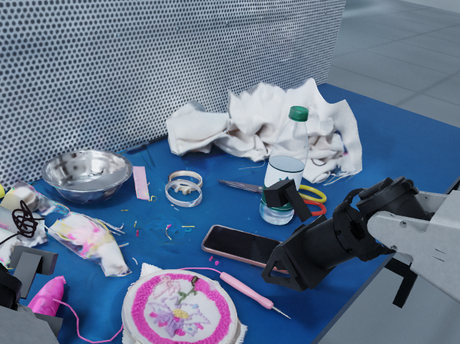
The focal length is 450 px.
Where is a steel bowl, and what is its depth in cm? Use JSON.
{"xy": [69, 169], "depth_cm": 90.3}
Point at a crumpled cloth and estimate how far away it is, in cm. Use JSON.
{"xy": [255, 99], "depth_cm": 104.7}
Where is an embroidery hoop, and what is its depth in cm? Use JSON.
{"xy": [177, 337], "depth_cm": 59.6}
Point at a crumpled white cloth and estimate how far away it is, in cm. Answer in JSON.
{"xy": [199, 132], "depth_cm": 109.5}
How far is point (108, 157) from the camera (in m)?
0.925
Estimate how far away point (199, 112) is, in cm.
113.6
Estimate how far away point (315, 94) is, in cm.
104.0
